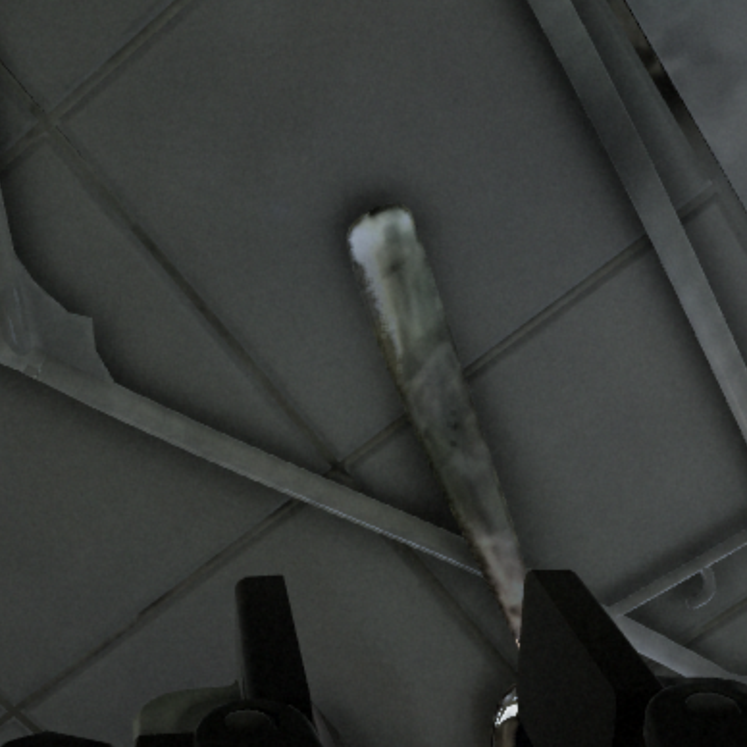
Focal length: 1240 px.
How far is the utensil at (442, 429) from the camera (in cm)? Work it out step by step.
True span ≈ 1.6 cm
Opposite edges: (417, 438), (479, 417)
Apparent span = √((479 − 417)² + (438 − 417)²) = 65 px
Distance from the camera = focal length × true span ÷ apparent span = 1240 × 1.6 ÷ 65 = 30.5 cm
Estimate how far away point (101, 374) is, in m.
0.291
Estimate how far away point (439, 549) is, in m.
0.320
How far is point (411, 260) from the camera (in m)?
0.287
